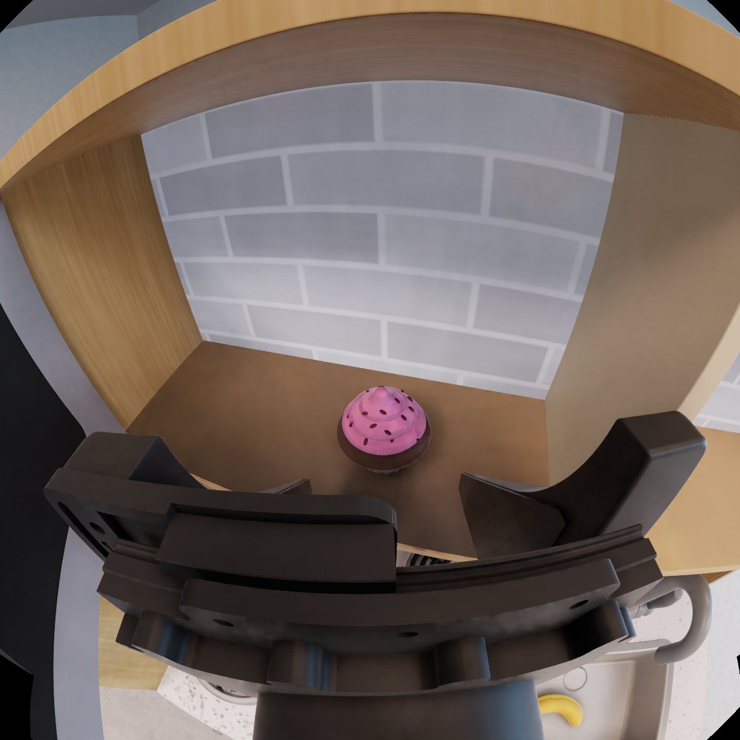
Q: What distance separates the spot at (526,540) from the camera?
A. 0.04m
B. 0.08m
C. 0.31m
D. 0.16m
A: B.
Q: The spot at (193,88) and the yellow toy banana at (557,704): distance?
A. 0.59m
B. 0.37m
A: A.
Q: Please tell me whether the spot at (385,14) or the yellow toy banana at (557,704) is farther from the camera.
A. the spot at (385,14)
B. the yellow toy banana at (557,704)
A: B.
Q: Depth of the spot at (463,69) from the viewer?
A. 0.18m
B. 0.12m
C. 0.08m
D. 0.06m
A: C.
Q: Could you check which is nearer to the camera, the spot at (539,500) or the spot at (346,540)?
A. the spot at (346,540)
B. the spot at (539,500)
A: A.
